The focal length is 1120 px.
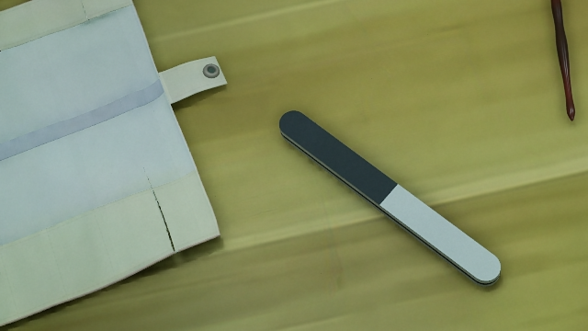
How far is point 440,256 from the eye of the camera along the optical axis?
71.9 cm

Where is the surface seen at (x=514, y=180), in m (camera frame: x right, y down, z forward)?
(0.145, 0.010, 0.740)

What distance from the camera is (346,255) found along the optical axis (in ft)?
2.391

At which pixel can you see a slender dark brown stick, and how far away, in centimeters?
(560, 41), 76.9 centimeters

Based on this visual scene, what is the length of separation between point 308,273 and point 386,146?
0.103 meters

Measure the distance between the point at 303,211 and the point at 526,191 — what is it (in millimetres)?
147

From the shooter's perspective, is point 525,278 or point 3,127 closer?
point 525,278

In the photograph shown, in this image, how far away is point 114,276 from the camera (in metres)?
0.731

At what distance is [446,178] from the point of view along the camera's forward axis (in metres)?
0.744

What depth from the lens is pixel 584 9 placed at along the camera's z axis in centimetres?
78.7

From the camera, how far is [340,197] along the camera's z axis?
74.6 cm

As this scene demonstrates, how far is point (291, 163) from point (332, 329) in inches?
4.68

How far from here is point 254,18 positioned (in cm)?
80.8

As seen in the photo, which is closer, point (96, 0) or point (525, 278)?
point (525, 278)

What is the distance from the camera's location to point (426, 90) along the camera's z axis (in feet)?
2.533

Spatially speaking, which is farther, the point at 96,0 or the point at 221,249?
the point at 96,0

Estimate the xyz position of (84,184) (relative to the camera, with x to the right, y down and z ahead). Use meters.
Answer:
(-0.143, 0.013, 0.762)

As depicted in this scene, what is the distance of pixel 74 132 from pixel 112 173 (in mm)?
44
